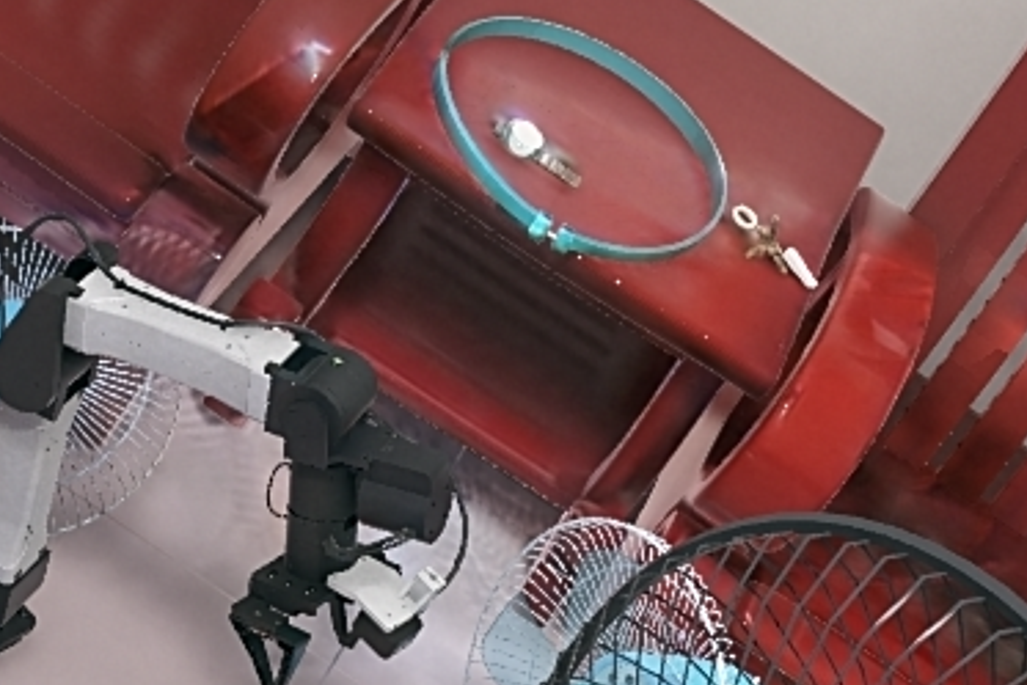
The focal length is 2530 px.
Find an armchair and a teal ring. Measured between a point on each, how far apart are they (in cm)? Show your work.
Armchair: at (12, 86), depth ≈ 239.4 cm
Teal ring: at (510, 202), depth ≈ 239.3 cm
Gap in the image plane ≈ 48.4 cm
Depth gap = 239.4 - 239.3 = 0.1 cm
Total distance = √(gap in the image plane² + depth gap²) = √(48.4² + 0.1²) = 48.4 cm
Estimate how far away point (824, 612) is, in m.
2.45
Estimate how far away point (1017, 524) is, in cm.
277.7
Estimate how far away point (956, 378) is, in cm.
274.7
